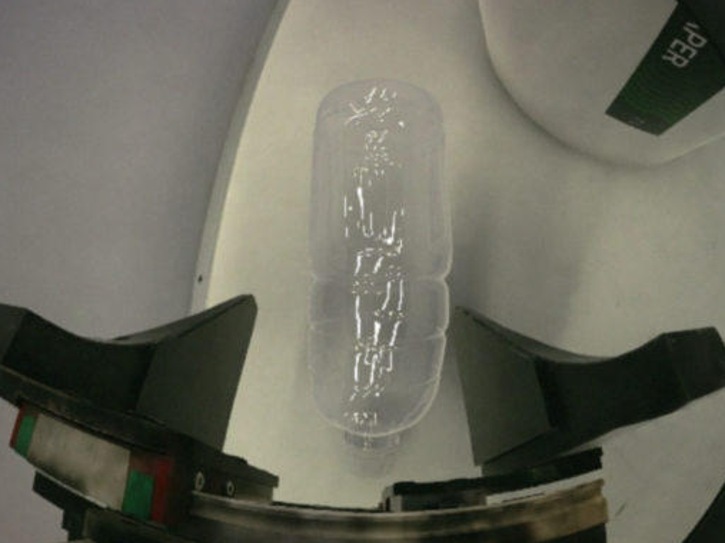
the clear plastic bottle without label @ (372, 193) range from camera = 0.128 metres
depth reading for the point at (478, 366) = 0.114 metres
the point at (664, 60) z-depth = 0.049 metres
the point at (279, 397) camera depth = 0.227 metres
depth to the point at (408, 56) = 0.185 metres
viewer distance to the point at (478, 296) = 0.176 metres
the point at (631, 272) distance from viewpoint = 0.143 metres
